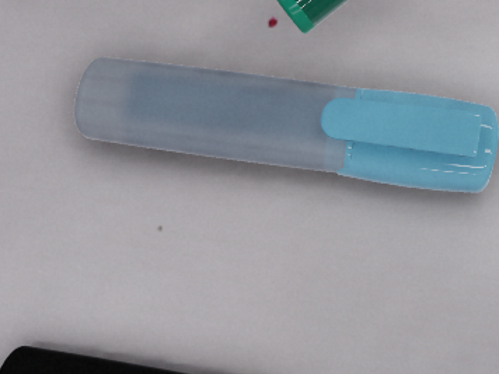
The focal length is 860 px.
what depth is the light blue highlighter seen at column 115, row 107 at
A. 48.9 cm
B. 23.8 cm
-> B
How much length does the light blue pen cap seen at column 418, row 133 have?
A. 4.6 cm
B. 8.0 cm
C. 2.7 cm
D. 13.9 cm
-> A
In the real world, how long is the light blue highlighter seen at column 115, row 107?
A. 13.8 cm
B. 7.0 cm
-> B
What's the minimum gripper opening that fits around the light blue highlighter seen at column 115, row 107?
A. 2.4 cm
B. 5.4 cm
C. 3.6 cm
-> A
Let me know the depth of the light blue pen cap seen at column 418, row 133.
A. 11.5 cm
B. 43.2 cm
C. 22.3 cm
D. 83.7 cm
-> C
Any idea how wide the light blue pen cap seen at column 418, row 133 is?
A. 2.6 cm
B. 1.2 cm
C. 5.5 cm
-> A
